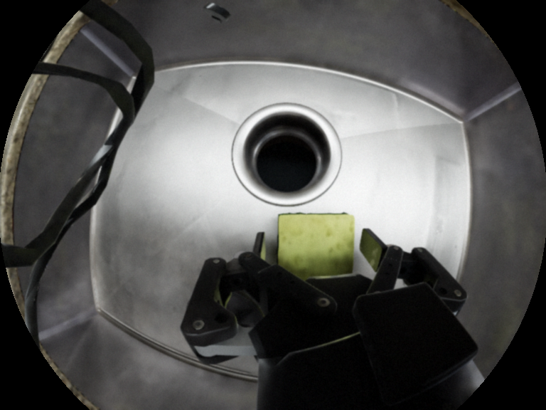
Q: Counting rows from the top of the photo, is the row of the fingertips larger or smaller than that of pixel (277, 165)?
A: Larger
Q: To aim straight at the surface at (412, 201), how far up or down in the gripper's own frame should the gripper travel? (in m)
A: up by 0.028
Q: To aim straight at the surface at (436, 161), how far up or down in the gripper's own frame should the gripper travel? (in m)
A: up by 0.076
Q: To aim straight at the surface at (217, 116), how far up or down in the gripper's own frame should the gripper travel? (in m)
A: up by 0.114
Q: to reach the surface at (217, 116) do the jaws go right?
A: No
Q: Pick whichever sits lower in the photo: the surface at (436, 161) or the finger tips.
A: The finger tips
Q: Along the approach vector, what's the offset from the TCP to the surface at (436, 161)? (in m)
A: 0.029
